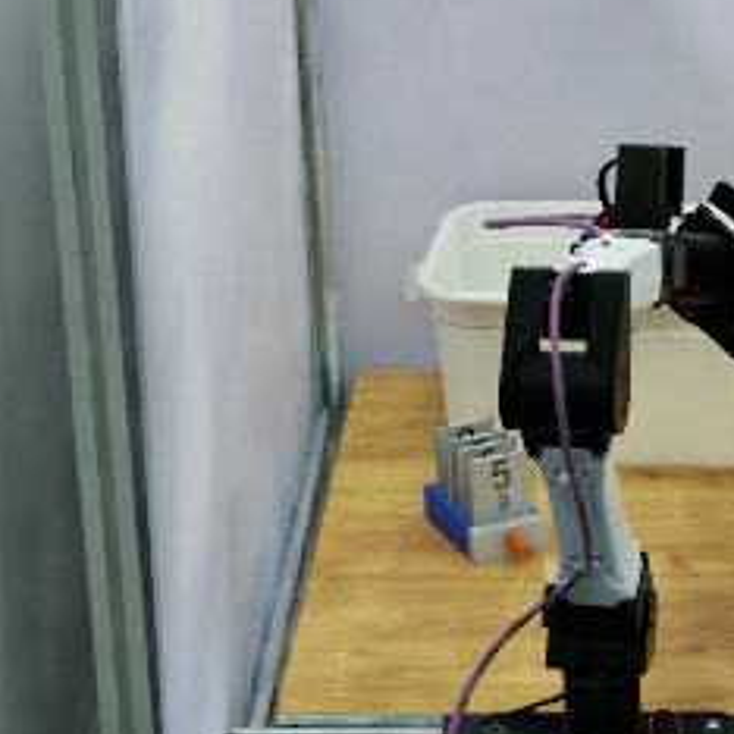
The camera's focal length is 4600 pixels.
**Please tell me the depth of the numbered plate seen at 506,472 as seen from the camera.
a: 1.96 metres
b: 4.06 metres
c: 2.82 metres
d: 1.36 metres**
b

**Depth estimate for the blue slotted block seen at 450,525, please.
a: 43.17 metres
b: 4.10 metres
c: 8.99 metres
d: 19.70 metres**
b

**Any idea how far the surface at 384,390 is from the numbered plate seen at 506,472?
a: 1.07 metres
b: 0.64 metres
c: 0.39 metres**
c

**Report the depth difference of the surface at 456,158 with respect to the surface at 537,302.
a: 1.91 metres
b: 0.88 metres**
b

